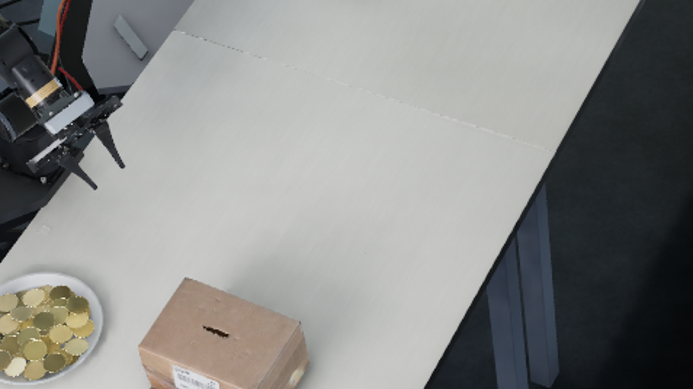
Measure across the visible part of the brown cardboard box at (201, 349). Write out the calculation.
Physical size: about 24.3 cm
Edge pixels: (138, 347), (309, 355)
Size in the image = sqrt((309 - 138)^2 + (355 - 347)^2) = 171 px
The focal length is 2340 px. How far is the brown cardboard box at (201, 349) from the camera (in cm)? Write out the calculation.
Distance = focal length * physical size / size in the image = 2340 * 24.3 / 171 = 332.5 cm
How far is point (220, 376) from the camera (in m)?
3.24
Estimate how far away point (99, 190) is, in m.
3.61
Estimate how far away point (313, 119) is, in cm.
367.4
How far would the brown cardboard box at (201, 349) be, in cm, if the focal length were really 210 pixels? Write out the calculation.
Distance = focal length * physical size / size in the image = 210 * 24.3 / 171 = 29.8 cm
